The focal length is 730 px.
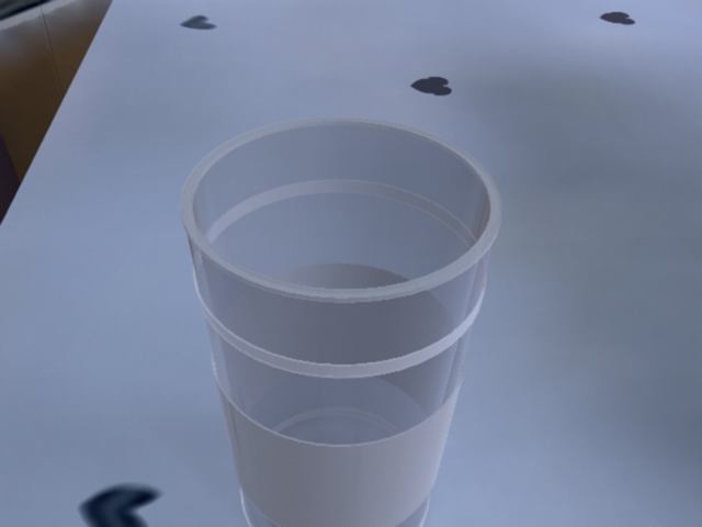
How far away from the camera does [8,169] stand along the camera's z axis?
0.728m

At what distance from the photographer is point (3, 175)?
0.716 meters

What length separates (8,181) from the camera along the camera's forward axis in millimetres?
725

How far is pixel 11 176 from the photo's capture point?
0.734 metres

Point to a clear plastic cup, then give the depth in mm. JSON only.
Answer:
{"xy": [310, 373], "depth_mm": 159}

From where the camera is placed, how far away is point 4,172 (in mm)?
719

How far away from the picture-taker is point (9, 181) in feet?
2.387

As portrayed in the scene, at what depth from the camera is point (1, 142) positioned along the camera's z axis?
71.8 centimetres
